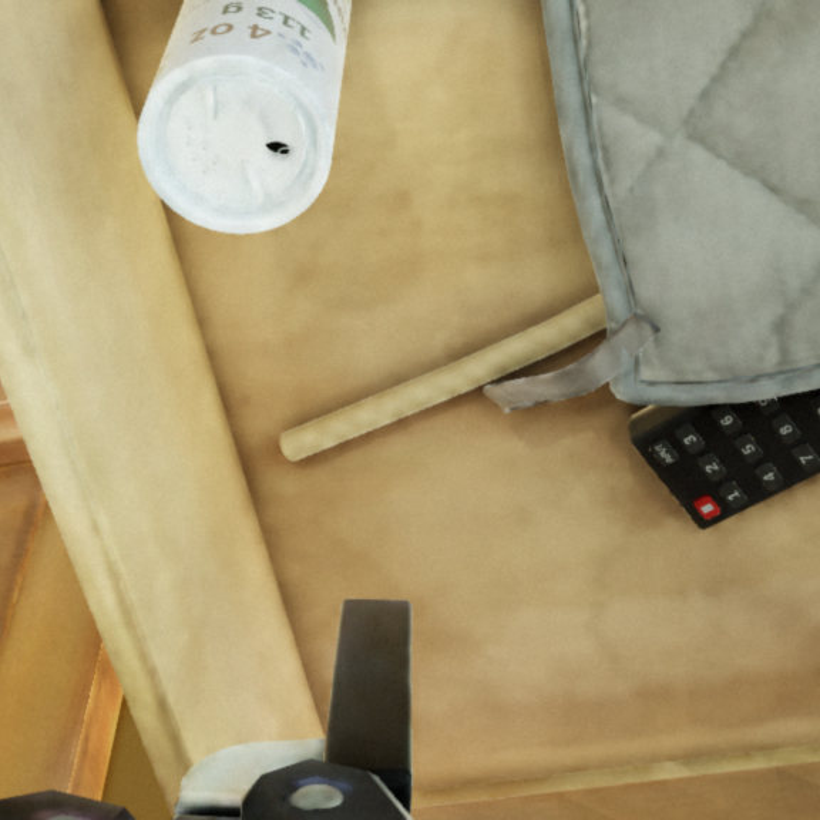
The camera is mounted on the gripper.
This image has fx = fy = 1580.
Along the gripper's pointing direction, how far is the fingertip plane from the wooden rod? about 292 mm
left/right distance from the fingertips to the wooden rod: 62 mm to the left
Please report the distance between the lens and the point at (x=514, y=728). about 547 mm
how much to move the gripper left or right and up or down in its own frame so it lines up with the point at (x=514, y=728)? 7 mm to the right; 185 mm down
